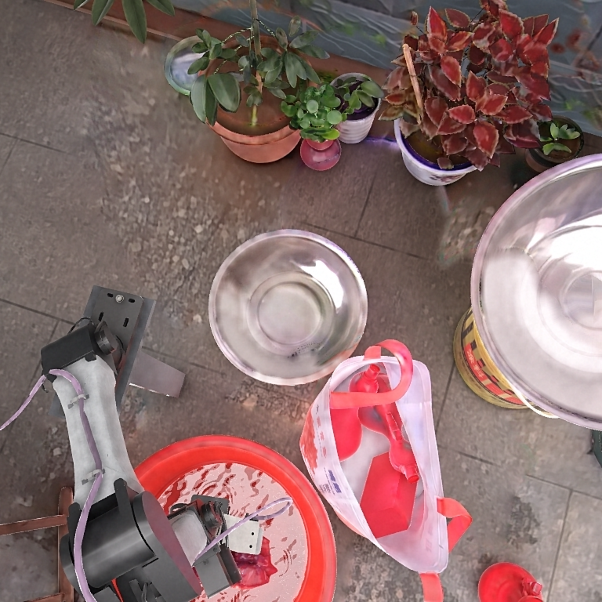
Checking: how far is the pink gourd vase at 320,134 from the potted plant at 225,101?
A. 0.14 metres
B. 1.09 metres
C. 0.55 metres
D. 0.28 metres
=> D
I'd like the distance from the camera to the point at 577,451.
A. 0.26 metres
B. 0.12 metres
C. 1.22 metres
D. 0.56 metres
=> C
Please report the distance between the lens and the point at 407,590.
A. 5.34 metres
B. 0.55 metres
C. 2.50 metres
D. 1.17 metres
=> D
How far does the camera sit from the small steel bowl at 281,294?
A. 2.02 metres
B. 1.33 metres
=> B
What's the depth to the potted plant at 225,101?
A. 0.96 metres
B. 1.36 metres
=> A
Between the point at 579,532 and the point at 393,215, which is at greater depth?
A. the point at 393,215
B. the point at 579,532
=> A
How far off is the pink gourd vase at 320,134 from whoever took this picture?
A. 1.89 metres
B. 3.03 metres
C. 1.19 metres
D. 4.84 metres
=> C
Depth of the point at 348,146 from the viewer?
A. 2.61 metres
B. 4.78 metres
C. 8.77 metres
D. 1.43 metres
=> D
